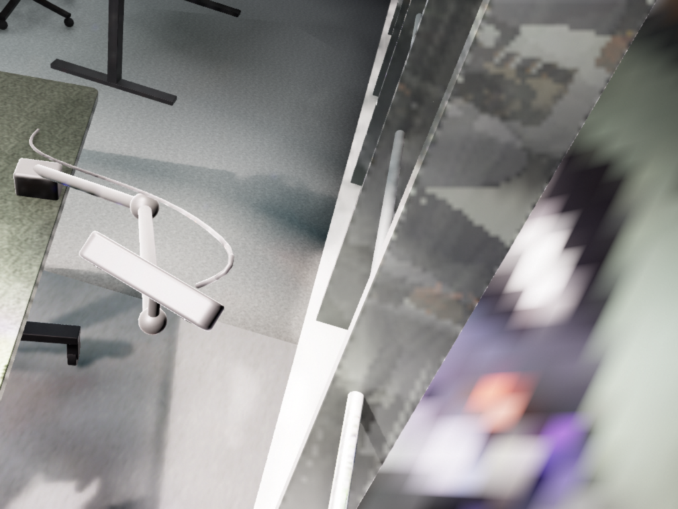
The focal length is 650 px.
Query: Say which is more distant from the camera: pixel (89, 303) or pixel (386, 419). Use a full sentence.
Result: Of the two, pixel (89, 303) and pixel (386, 419), the farther is pixel (89, 303).
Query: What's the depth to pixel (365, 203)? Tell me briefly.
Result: The camera's distance to pixel (365, 203) comes out to 2.17 m.
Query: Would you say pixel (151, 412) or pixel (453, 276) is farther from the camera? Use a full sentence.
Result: Of pixel (151, 412) and pixel (453, 276), the more remote from the camera is pixel (151, 412).
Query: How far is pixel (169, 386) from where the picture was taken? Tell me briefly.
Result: Pixel (169, 386) lies at roughly 2.21 m from the camera.
